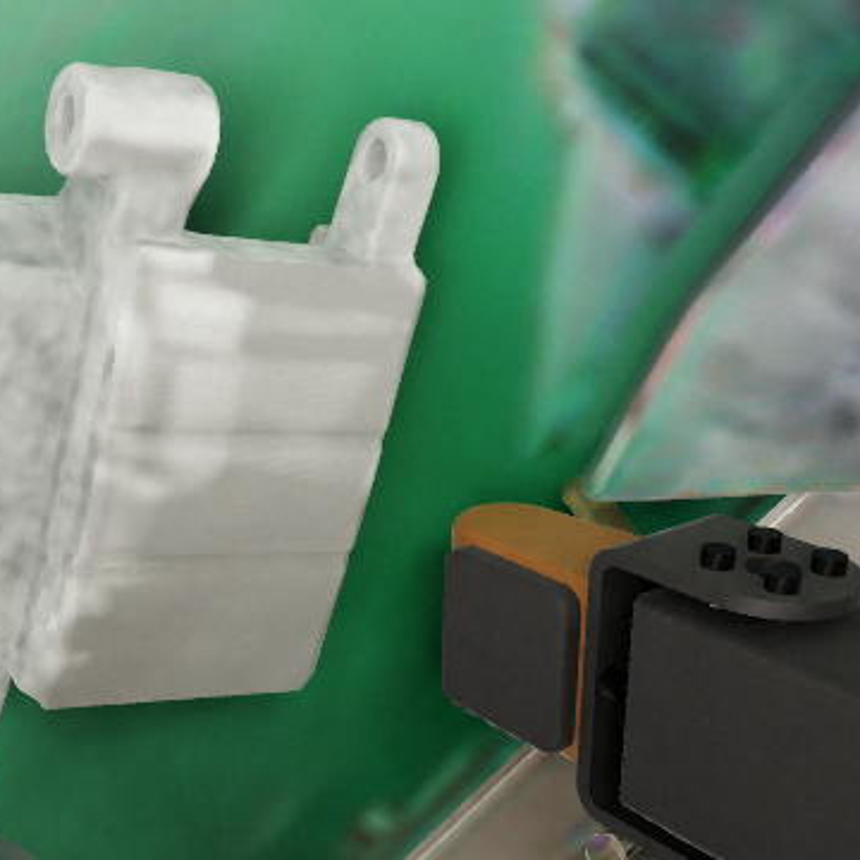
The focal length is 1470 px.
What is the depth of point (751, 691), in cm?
15.5
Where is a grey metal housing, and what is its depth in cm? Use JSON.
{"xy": [94, 474], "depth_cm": 18.2}
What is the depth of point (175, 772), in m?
0.248
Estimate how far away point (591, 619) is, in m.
0.174
